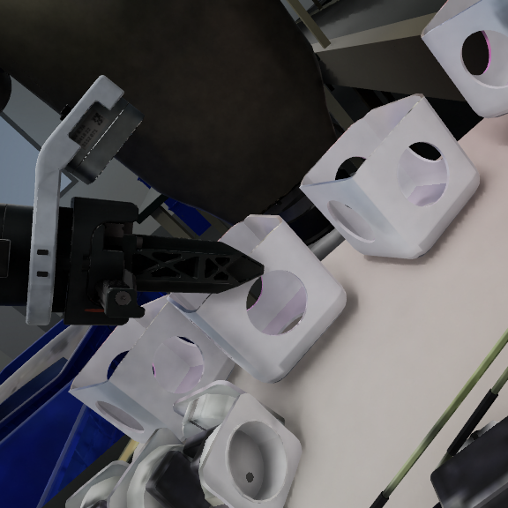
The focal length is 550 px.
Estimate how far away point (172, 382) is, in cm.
45.9
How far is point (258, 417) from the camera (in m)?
0.28
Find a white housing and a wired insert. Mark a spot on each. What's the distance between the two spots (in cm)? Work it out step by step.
White housing: pixel (291, 283), depth ≈ 41.7 cm
Wired insert: pixel (472, 476), depth ≈ 17.2 cm
Gap in the image plane ≈ 8.8 cm
Depth gap = 41.7 − 17.2 = 24.5 cm
Straight-line distance = √(gap in the image plane² + depth gap²) = √(8.8² + 24.5²) = 26.0 cm
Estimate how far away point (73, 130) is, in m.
0.25
